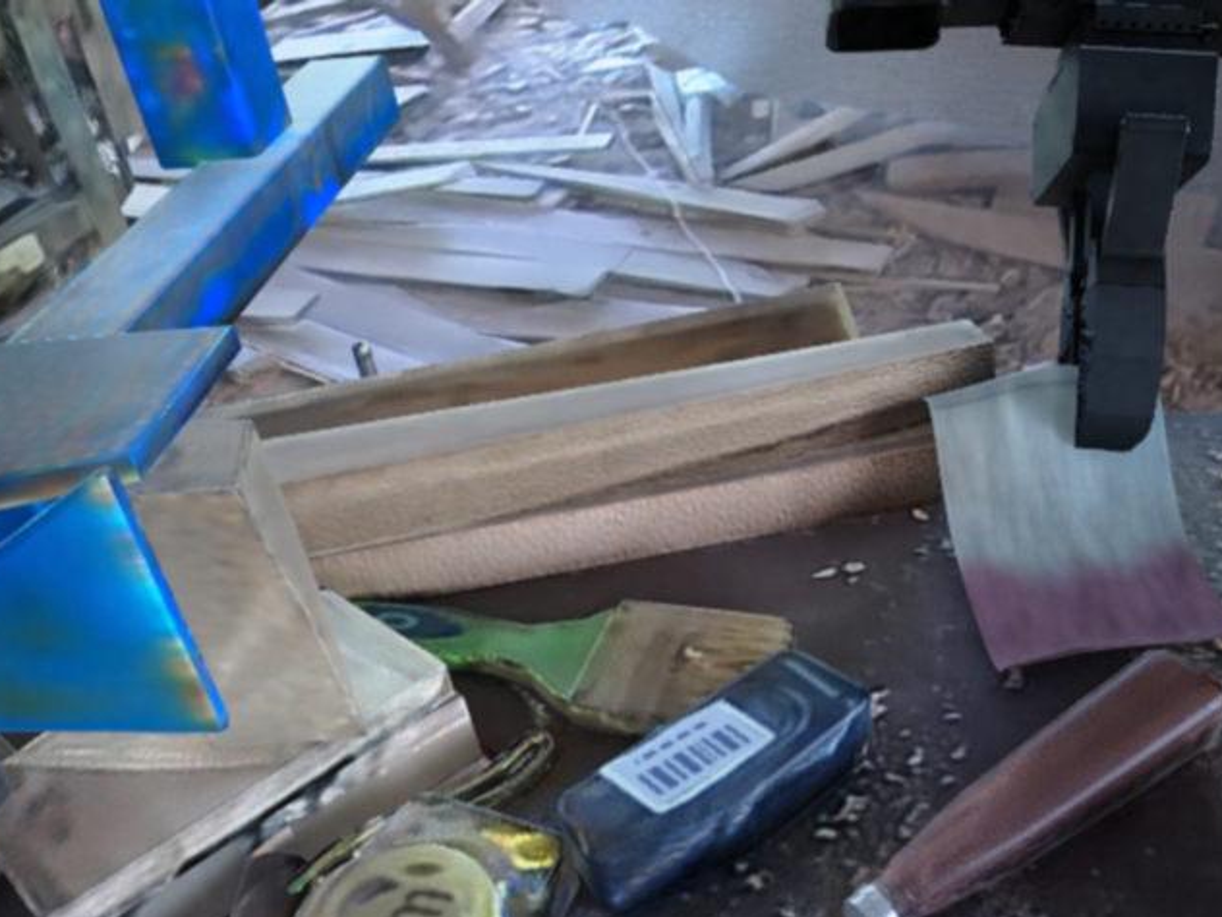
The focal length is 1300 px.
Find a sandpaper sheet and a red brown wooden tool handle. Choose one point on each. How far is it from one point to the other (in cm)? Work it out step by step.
Sandpaper sheet: pixel (1062, 563), depth ~ 50.7 cm
Red brown wooden tool handle: pixel (1012, 827), depth ~ 39.1 cm
Offset in the image plane ~ 8.4 cm
Depth offset = 50.7 - 39.1 = 11.6 cm
Straight-line distance = sqrt(offset in the image plane**2 + depth offset**2) = sqrt(8.4**2 + 11.6**2) = 14.3 cm
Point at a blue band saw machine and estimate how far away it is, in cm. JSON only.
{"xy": [45, 583], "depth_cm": 19.0}
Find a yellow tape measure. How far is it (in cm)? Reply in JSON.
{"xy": [476, 846], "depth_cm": 40.3}
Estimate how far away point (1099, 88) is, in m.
0.498
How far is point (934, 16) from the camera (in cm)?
54.5
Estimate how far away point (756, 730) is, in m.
0.425
